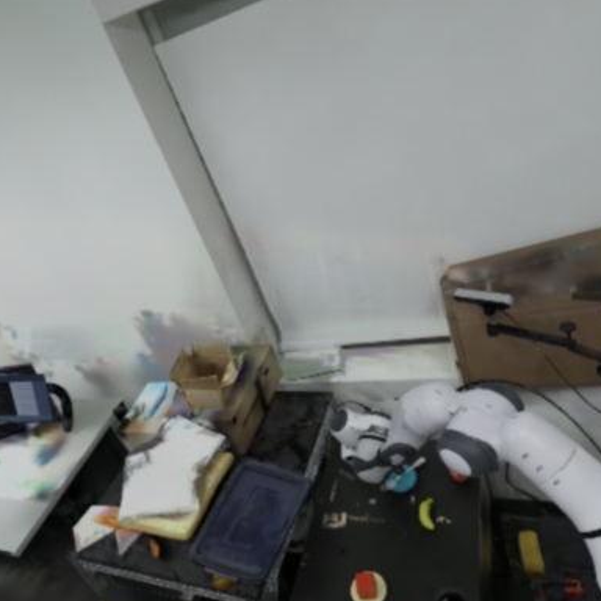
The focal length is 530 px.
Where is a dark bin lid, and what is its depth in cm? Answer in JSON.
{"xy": [235, 550], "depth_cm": 153.4}
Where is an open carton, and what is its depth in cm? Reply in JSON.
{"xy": [216, 384], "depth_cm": 184.7}
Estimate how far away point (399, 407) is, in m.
1.241
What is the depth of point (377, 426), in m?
1.423
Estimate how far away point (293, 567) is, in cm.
180.2
